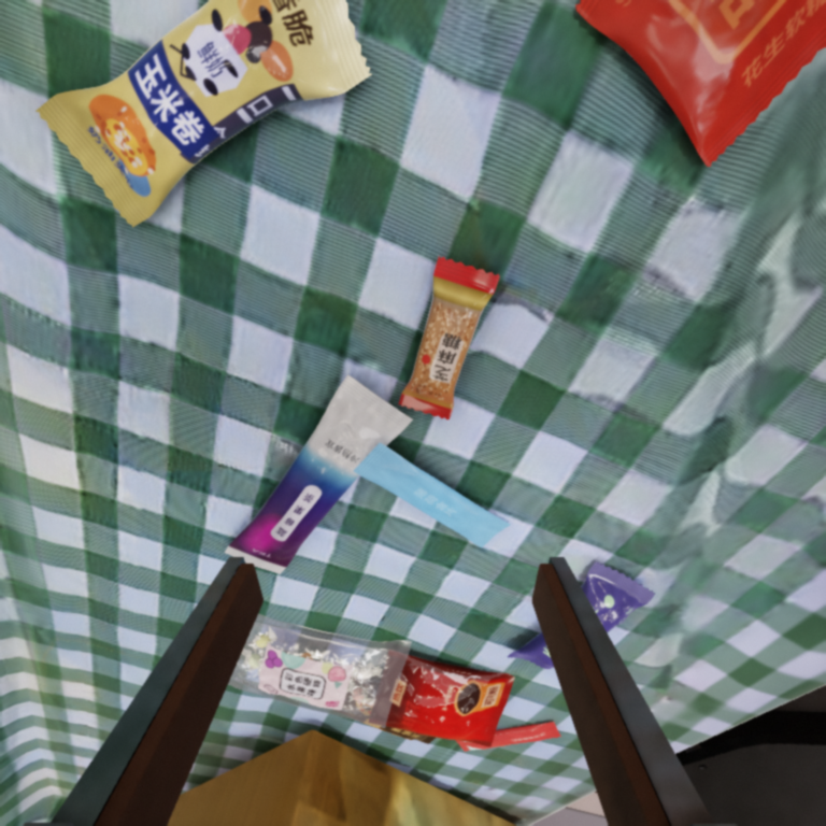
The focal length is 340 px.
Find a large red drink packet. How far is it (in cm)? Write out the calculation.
Location: (417, 694)
Edges: (395, 691), (503, 711)
Apparent size = √((503 − 395)² + (711 − 691)²) = 110 px
Actual size ≈ 9.3 cm
Depth = focal length × actual size ÷ apparent size = 340 × 9.3 ÷ 110 = 28.7 cm
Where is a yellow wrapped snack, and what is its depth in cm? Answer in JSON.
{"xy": [150, 108], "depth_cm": 11.4}
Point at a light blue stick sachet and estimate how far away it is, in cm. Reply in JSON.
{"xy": [459, 511], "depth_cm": 19.8}
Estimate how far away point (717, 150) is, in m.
0.122
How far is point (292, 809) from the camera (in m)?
0.275
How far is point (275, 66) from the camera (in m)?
0.109
